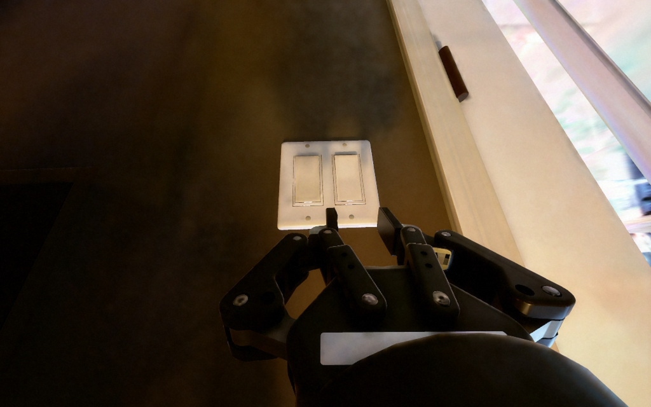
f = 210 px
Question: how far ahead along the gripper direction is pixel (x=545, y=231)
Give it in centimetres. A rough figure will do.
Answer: 3 cm or so.

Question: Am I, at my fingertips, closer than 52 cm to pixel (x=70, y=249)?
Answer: Yes.

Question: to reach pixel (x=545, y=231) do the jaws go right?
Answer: Yes.

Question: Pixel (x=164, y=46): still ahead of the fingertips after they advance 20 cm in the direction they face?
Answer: Yes.

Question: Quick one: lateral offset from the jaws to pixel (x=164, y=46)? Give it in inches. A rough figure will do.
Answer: Close to 11 in left.

